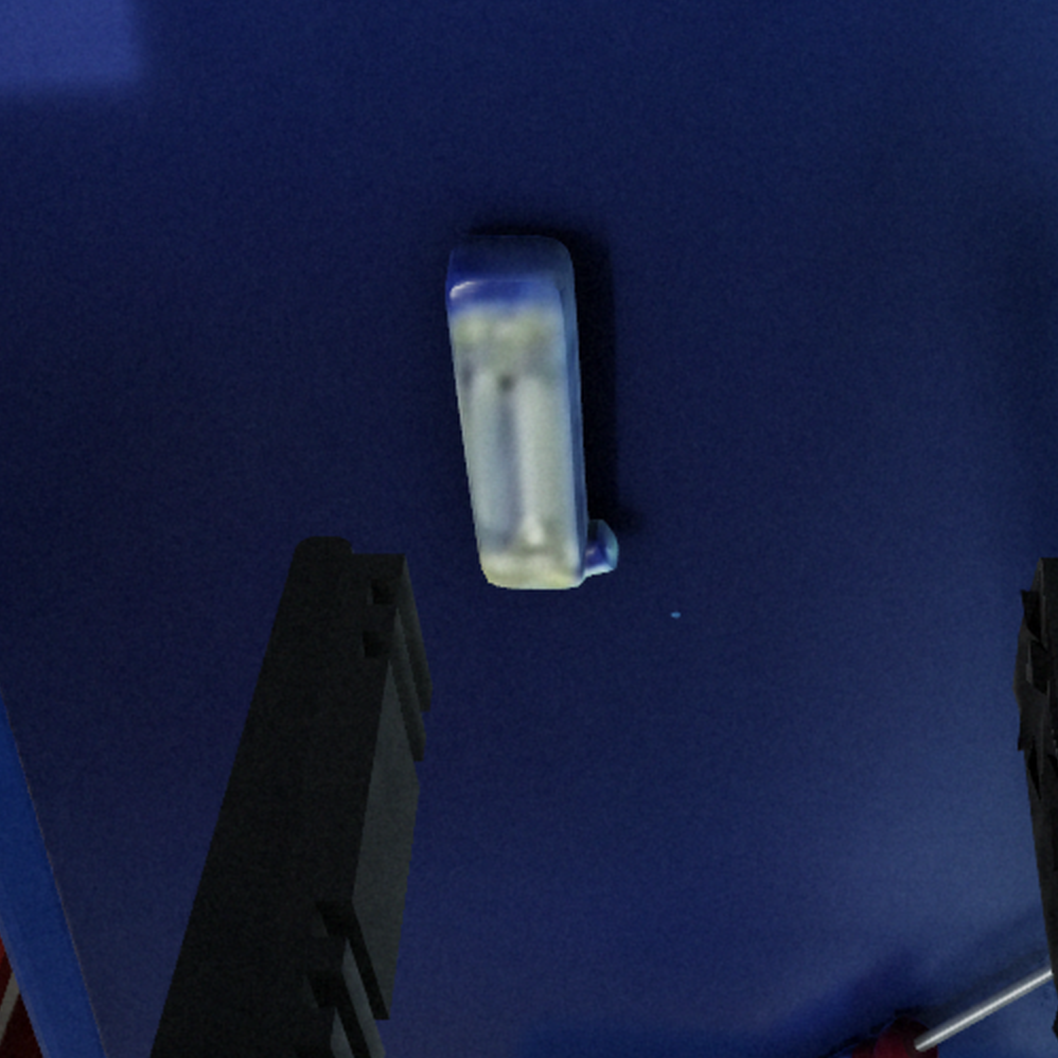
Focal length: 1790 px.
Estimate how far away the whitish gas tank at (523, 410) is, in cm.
22.2
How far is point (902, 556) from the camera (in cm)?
25.4
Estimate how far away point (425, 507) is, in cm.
24.7
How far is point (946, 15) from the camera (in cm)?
18.6
